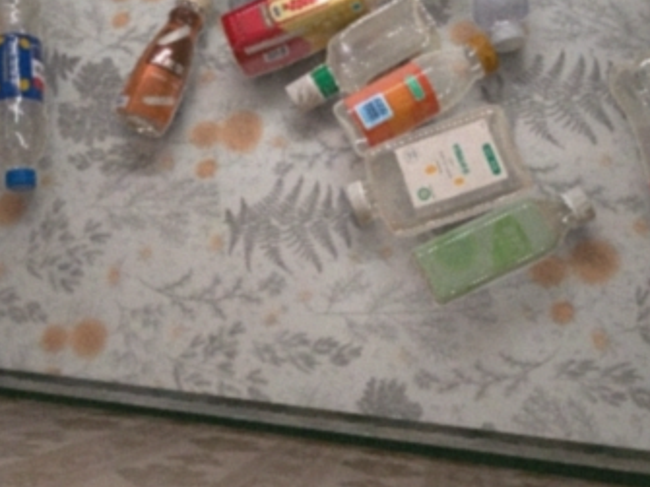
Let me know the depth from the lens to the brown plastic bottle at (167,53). about 65.1 cm
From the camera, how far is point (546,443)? about 61.1 cm
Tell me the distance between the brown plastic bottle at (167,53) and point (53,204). about 21.4 cm
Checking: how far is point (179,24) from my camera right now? about 66.6 cm
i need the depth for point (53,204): about 70.8 cm
